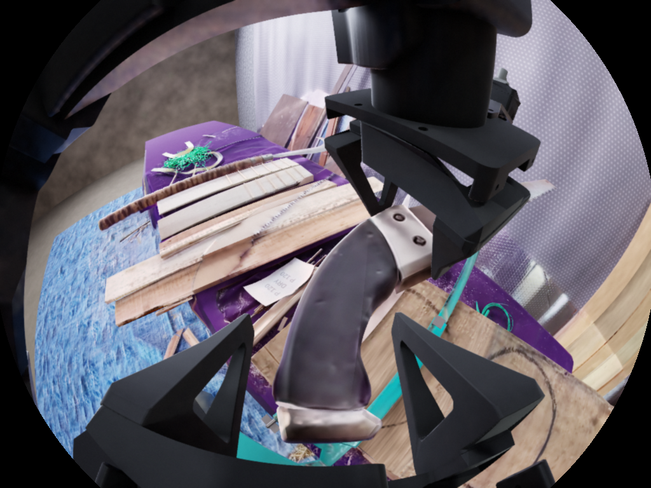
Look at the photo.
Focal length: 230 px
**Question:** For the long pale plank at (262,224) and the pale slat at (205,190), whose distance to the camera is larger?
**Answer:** the pale slat

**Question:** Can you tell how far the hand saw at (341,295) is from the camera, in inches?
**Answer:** around 4.7 in

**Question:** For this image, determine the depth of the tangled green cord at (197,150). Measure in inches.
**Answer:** around 25.6 in

